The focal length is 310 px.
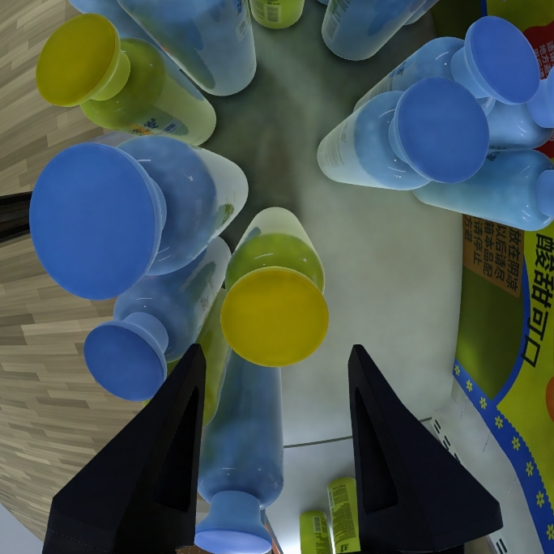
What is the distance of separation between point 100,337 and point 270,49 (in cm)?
27.6

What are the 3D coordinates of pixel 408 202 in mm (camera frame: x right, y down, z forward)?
(130, -73, 284)

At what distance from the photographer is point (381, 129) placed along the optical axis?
0.12 metres

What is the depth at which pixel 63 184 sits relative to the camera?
70mm

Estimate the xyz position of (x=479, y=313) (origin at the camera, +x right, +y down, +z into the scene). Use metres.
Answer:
(0.211, 0.040, 0.277)

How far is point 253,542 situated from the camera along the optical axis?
12.5 cm

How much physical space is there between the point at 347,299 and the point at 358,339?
0.169 feet

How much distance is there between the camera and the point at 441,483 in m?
0.05

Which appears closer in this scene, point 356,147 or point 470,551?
point 356,147

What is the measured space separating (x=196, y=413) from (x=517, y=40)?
0.650ft

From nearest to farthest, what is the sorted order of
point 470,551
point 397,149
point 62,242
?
point 62,242, point 397,149, point 470,551

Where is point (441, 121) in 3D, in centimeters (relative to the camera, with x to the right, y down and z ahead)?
(5.7, -5.4, 8.9)

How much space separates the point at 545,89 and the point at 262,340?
0.18m

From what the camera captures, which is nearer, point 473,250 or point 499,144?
point 499,144

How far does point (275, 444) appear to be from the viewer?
188mm

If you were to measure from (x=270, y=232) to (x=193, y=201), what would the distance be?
49 millimetres

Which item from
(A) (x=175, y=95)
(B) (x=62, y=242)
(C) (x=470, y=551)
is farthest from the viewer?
(C) (x=470, y=551)

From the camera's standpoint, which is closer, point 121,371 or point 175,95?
point 121,371

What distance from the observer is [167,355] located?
0.15 meters

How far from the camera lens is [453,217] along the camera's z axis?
288mm

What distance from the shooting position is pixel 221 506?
0.466 feet

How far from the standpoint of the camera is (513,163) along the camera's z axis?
0.13 metres

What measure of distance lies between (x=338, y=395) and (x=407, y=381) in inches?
3.53
